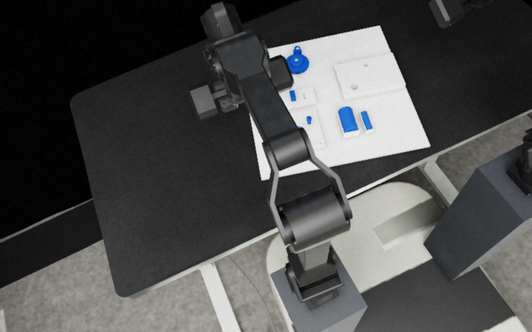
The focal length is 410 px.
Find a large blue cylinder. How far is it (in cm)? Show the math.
Position in the image: (345, 111)
Edges: (343, 107), (351, 131)
Size in the image = sqrt((351 - 343)^2 + (131 - 107)^2) = 25 px
Physical size ≈ 6.1 cm
Distance = focal length * physical size / size in the image = 410 * 6.1 / 25 = 100.0 cm
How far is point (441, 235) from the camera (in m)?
1.205
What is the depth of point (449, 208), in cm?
108.5
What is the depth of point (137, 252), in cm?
88.7
